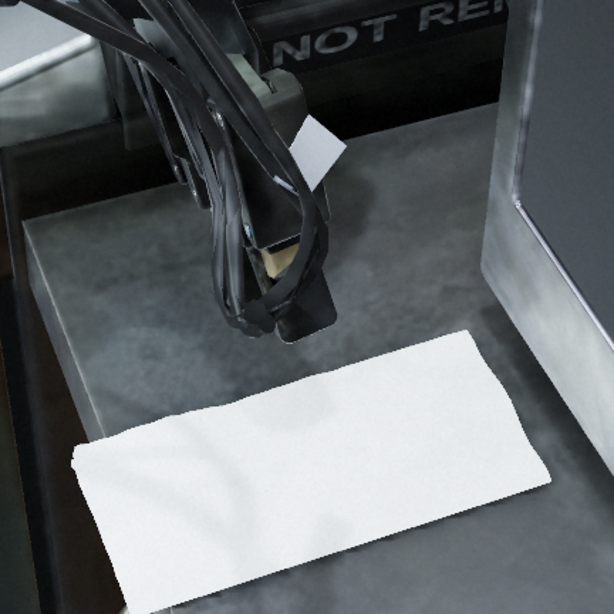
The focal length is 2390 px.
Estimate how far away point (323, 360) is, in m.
0.893
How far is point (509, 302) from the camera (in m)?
0.877
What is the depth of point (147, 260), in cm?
91.8
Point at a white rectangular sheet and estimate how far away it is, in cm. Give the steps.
Pixel: (239, 491)
Endpoints: (101, 533), (510, 400)
Apparent span = √((510 - 101)² + (533 - 400)²) = 430 px
Physical span ≈ 15.7 cm
Depth = focal length · physical span / apparent span = 2390 · 15.7 / 430 = 87.3 cm
